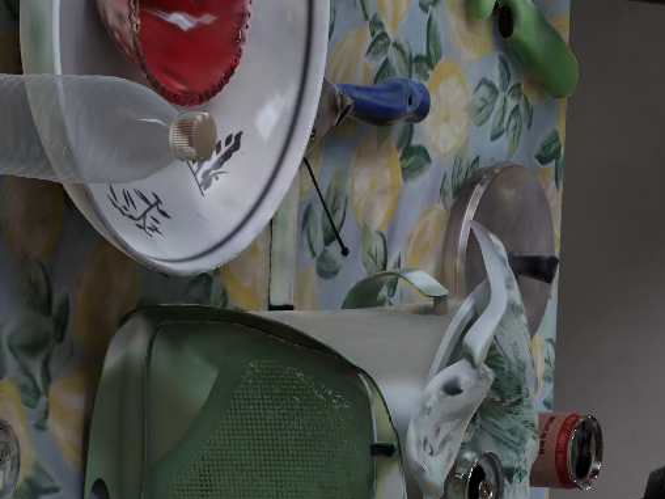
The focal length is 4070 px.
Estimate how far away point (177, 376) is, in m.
2.62
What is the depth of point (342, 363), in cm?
257.2
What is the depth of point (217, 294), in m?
2.77
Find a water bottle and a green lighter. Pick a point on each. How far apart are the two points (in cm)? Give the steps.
Water bottle: at (96, 122), depth ~ 235.1 cm
Green lighter: at (537, 58), depth ~ 312.5 cm
Difference in the image plane ~ 27.9 cm
Depth difference = 312.5 - 235.1 = 77.4 cm
Straight-line distance = sqrt(difference in the image plane**2 + depth difference**2) = sqrt(27.9**2 + 77.4**2) = 82.3 cm
